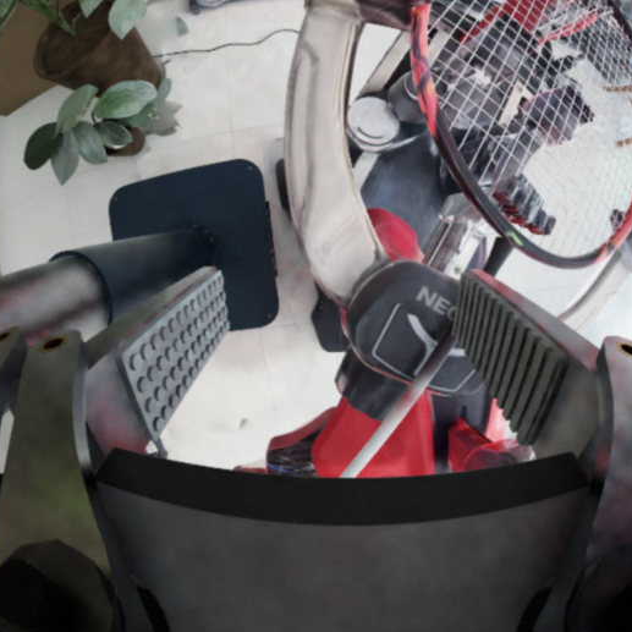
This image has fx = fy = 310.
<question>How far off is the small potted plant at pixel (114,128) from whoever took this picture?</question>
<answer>73.7 cm</answer>
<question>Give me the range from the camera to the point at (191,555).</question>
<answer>1.8 cm</answer>
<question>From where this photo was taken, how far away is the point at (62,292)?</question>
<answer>27.8 cm</answer>
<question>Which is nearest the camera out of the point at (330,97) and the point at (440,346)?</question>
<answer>The point at (330,97)</answer>
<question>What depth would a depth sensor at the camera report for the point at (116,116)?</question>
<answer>63.1 cm</answer>
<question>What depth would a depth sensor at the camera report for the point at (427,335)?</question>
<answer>14.7 cm</answer>
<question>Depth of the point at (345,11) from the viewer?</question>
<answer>9.9 cm</answer>
